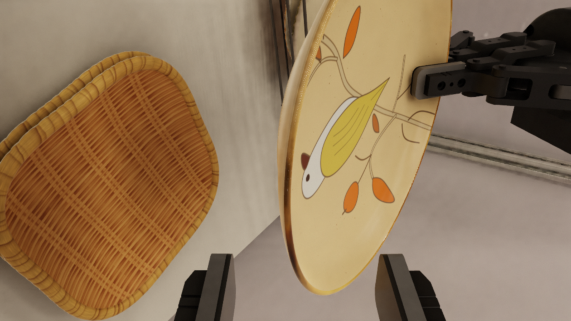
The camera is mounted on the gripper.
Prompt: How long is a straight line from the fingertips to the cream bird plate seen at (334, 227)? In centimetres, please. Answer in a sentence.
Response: From the end effector fingertips to the cream bird plate seen at (334, 227) it is 12.9cm.

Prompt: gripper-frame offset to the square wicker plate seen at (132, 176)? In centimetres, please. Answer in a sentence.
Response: It's 14.5cm to the left, 10.8cm down and 23.6cm forward in the gripper's frame.

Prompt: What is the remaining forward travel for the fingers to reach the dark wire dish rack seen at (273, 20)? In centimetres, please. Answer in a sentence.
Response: The approach depth from the fingertips to the dark wire dish rack seen at (273, 20) is about 42.8cm.

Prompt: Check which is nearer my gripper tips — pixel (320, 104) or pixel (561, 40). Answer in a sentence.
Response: Between pixel (320, 104) and pixel (561, 40), the closer to the fingers is pixel (320, 104).

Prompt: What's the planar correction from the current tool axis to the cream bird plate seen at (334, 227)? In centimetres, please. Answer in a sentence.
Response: It's 2.3cm to the right and 6.4cm down in the gripper's frame.

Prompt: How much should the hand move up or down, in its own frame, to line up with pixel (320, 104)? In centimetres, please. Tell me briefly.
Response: Shift 2.2cm up.

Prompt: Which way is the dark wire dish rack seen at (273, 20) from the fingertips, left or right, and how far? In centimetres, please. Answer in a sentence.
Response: I need to move sideways to line up with the dark wire dish rack seen at (273, 20), and the move is 2.1cm to the left.

